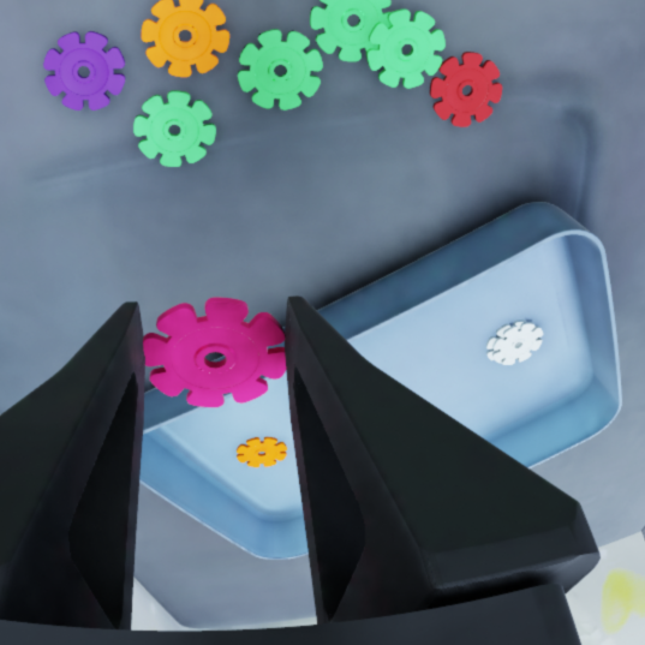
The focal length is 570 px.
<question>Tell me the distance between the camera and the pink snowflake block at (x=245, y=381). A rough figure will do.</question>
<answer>Approximately 0.13 m.</answer>
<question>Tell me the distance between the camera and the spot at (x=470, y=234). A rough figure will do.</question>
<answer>Approximately 0.25 m.</answer>
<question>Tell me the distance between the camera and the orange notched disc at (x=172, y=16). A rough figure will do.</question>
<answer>Approximately 0.17 m.</answer>
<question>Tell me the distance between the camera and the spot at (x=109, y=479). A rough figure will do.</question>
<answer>Approximately 0.10 m.</answer>
